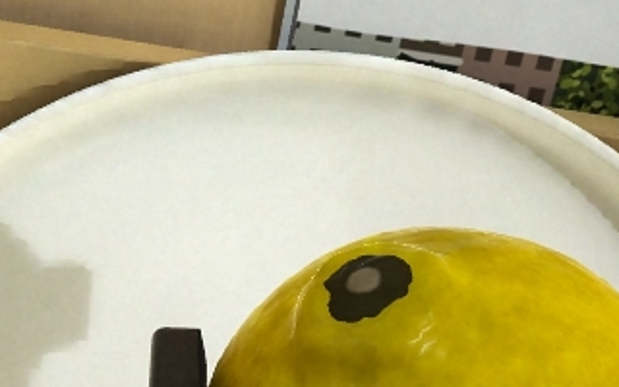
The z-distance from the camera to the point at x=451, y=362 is 12.5 cm.
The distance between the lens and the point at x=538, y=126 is 26.3 cm.
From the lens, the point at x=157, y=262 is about 28.1 cm away.
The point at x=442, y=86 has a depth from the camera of 25.6 cm.
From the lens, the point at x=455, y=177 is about 27.8 cm away.
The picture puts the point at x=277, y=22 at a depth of 30.4 cm.
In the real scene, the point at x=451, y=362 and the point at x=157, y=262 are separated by 16.5 cm, point to point.
